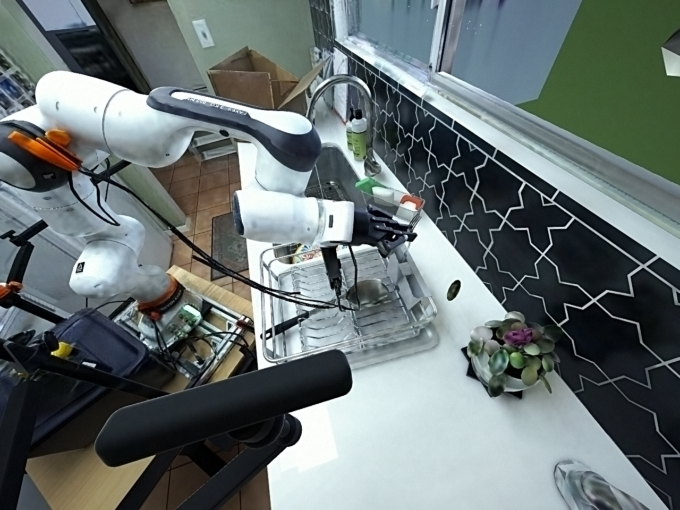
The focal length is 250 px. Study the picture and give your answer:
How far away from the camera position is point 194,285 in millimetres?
1062

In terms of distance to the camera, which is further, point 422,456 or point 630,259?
point 422,456

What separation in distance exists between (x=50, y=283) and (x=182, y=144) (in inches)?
67.42

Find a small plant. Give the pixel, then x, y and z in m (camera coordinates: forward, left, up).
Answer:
[515,357], at (0.441, -0.309, -0.180)

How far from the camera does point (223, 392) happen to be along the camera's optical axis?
0.587 ft

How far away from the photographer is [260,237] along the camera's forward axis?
0.400m

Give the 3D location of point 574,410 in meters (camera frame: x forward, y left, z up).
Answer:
(0.501, -0.470, -0.312)

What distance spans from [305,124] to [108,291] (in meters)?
0.631

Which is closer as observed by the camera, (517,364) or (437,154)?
(517,364)

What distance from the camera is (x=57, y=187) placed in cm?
42.6

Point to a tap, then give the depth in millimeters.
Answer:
(340, 78), 779 millimeters

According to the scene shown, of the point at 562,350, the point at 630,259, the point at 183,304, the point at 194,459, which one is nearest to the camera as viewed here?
the point at 630,259

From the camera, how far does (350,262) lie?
79.1cm

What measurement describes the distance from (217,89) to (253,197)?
3.868 feet

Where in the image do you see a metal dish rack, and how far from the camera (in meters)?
(273,356), 0.547 meters

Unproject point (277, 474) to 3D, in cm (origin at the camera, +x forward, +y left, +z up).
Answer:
(49.1, 12.2, -43.0)

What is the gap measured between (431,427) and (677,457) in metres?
0.351

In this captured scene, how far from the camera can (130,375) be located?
0.664 m

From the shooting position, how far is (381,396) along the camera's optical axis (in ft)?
1.818

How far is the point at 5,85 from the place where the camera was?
1.178 m
